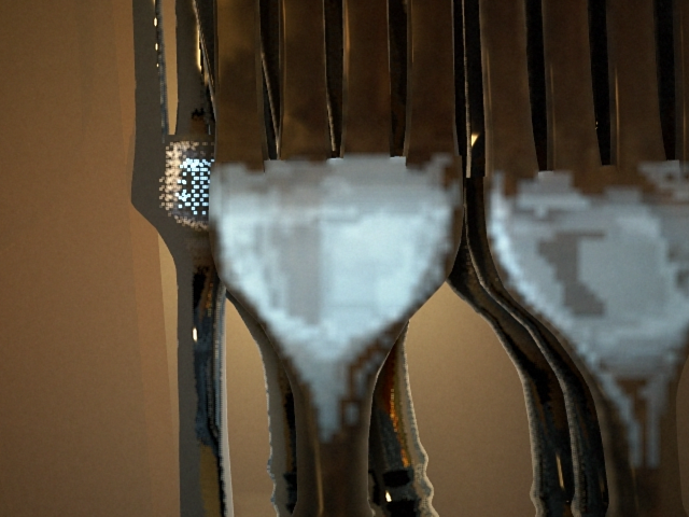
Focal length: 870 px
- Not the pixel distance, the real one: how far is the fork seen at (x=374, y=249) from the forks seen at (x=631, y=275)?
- around 1.0 inches
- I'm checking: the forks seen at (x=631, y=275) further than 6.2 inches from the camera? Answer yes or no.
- no
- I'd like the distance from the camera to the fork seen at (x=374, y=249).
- around 3.3 inches
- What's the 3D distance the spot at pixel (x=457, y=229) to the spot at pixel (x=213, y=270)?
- around 1.2 inches
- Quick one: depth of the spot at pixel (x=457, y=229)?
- around 3.3 inches
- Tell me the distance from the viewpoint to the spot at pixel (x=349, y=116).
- around 3.3 inches
